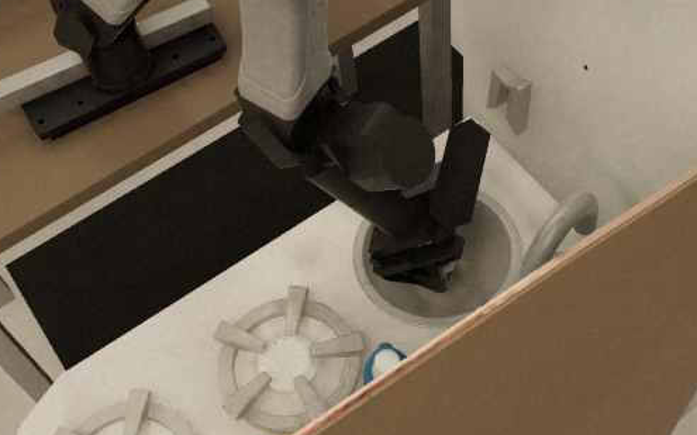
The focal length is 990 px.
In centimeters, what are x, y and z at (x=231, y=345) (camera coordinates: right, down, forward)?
(-10.6, 11.6, 89.4)

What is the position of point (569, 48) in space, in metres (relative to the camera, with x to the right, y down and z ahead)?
(0.176, -0.135, 0.791)

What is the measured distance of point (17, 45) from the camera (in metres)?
1.003

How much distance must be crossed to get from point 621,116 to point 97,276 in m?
0.991

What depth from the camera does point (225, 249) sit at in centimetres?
154.8

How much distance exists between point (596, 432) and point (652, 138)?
14.48 inches

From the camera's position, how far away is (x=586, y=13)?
2.439 feet

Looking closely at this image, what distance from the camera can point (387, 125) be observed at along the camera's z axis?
2.543ft

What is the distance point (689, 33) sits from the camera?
0.654 metres

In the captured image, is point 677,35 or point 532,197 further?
point 532,197

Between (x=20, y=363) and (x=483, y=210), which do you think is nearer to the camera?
(x=483, y=210)

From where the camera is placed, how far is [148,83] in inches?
36.93

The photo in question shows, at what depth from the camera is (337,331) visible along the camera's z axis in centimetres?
90.0

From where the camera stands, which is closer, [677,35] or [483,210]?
[677,35]

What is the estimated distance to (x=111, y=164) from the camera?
35.93 inches

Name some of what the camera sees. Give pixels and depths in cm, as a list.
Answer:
- spout [561, 221]: 76.2 cm

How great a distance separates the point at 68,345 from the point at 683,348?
3.002 ft

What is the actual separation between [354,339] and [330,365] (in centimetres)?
3.6
